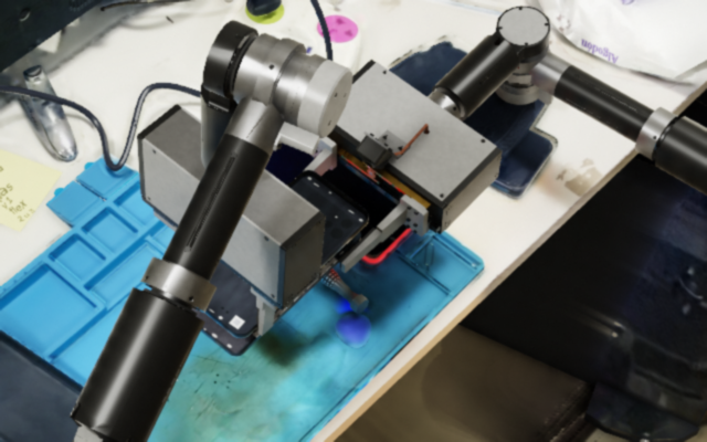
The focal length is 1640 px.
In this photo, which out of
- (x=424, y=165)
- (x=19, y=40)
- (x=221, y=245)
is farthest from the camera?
(x=19, y=40)

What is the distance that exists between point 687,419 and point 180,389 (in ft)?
3.691

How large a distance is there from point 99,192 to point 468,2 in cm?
44.2

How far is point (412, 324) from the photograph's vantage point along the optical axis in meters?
1.496

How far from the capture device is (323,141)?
146.6 cm

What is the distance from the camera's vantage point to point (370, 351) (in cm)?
147.8

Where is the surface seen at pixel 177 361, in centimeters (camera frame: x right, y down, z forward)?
(-11.5, 9.2, 107.0)

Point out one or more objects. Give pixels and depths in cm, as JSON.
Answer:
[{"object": "blue pry pick", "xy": [349, 335], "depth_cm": 148.3}, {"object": "black power cable", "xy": [138, 111], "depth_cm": 159.4}, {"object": "dark blue slab", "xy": [512, 176], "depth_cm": 158.7}]

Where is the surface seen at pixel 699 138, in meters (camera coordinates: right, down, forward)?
(0.314, -0.075, 1.489)

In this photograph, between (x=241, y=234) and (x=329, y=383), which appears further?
(x=329, y=383)

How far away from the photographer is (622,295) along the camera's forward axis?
7.251 feet

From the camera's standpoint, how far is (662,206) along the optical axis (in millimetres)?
2029

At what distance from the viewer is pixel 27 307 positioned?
4.864ft

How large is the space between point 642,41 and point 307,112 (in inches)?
26.74

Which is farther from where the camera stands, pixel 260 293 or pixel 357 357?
pixel 357 357

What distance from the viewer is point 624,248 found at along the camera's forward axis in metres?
2.129

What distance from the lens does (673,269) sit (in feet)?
6.939

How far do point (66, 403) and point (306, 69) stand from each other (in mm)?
479
